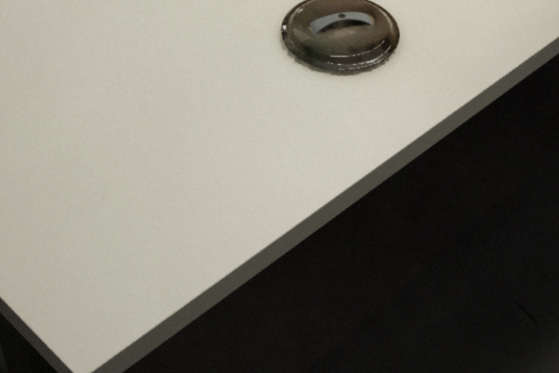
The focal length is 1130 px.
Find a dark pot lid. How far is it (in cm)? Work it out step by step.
Position in the image: (330, 18)
Edge pixels: (280, 32), (399, 32)
Size in pixels = 399 − 280 = 119 px
True size ≈ 11.4 cm
Distance from the camera = focal length × true size / size in pixels = 1130 × 11.4 / 119 = 108.3 cm
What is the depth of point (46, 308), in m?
0.841
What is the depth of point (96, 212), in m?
0.912
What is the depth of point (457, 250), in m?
1.895
